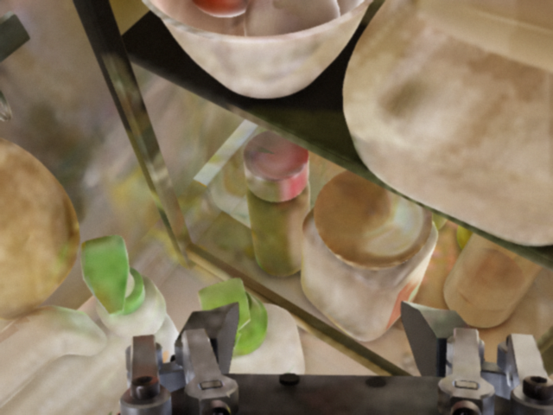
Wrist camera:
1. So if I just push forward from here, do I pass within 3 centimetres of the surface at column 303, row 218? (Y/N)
Y
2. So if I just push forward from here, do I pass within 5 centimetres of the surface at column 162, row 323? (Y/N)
N
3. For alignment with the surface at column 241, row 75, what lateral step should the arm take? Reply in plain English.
3.8 centimetres left to line up with the surface at column 241, row 75.
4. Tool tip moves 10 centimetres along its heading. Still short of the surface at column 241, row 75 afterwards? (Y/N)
N
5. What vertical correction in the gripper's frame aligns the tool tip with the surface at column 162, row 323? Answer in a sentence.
The gripper's vertical error to the surface at column 162, row 323, expressed in its own frame, is 7.0 centimetres down.
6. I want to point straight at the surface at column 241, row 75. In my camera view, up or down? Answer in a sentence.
Go up to aim at the surface at column 241, row 75.
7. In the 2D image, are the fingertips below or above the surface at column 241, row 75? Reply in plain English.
The fingertips appear below the surface at column 241, row 75 in the 2D image.
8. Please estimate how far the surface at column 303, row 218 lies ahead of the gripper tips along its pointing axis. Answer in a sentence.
I'd say 30.1 centimetres.
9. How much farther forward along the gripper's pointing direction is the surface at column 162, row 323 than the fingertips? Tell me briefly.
18.2 centimetres more.
